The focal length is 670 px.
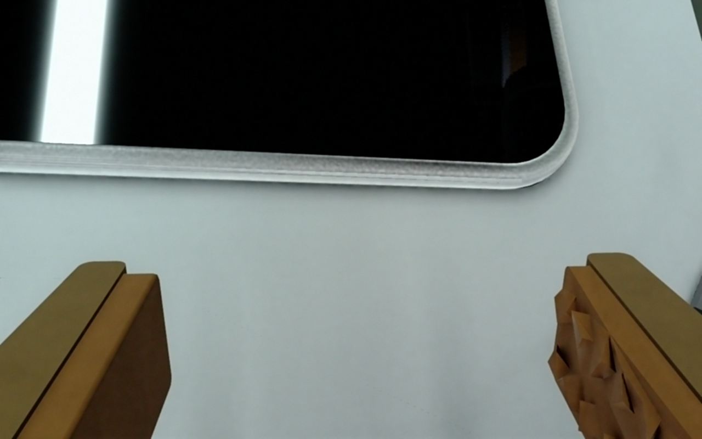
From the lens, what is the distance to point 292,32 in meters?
0.149

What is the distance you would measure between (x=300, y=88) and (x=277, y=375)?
60 millimetres

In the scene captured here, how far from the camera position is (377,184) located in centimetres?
14.5

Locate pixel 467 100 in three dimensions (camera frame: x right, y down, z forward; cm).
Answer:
(2.7, -2.7, 15.4)

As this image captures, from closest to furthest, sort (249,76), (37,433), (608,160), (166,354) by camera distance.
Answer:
(37,433) → (166,354) → (249,76) → (608,160)

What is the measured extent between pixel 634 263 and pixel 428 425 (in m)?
0.081

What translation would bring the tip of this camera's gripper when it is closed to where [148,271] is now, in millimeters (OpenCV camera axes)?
(-40, 0, 66)

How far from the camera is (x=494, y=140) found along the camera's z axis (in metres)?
0.152

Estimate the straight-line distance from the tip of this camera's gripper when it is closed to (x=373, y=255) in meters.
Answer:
0.078

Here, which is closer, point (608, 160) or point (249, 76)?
point (249, 76)

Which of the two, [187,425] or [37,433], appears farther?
[187,425]

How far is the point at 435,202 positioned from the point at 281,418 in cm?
5.7

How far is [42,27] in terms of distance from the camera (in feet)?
0.443

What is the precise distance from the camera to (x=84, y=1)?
13.9 centimetres

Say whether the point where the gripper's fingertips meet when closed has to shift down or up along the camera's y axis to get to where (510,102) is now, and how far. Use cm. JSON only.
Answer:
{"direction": "up", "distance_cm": 3.7}

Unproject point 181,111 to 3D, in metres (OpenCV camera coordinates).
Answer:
(-0.034, -0.022, 0.136)

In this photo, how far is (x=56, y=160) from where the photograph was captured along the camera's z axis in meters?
0.127

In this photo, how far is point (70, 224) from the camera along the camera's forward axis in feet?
0.426

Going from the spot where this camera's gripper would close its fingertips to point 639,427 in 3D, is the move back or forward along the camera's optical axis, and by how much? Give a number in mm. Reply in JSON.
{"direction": "back", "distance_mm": 18}

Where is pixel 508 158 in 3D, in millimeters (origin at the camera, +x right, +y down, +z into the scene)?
(35, -14, 151)

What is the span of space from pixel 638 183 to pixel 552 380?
0.056 metres

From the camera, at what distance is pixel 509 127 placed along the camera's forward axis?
15.4cm

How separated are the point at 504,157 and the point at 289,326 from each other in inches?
2.40

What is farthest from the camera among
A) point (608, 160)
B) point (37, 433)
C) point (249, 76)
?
point (608, 160)

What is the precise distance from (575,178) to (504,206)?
0.021m

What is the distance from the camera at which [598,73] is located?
174 mm

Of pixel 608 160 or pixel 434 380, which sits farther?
pixel 608 160
